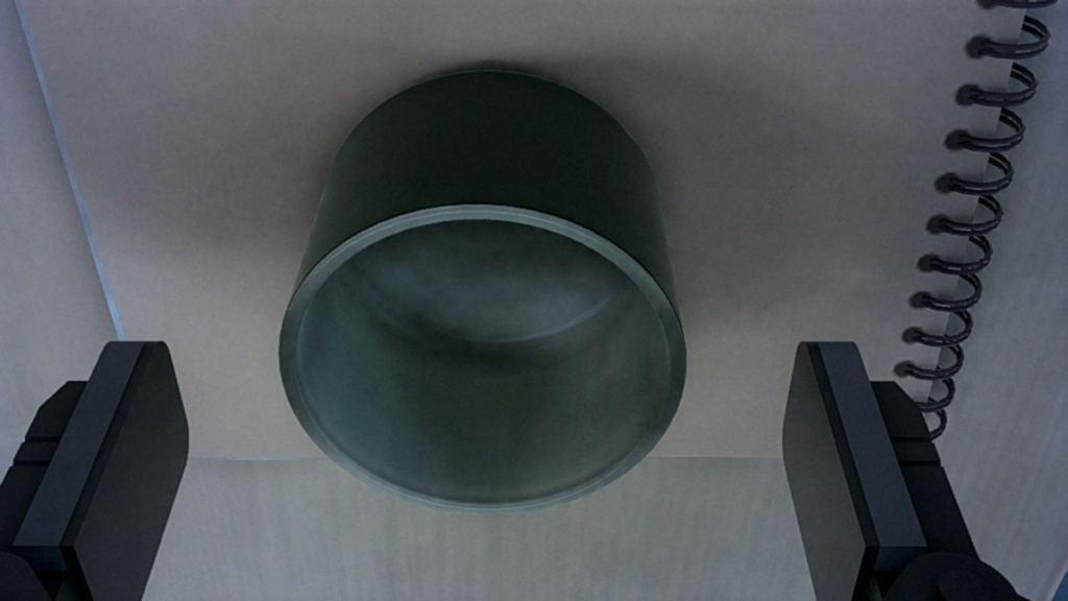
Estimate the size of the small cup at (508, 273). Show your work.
Physical span: about 6.6 cm
Edge pixels: (435, 508), (567, 86)
Apparent span = sqrt((567 - 435)^2 + (508 - 86)^2) = 442 px
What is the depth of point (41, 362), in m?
0.227
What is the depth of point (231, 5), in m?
0.169
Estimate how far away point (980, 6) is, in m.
0.168
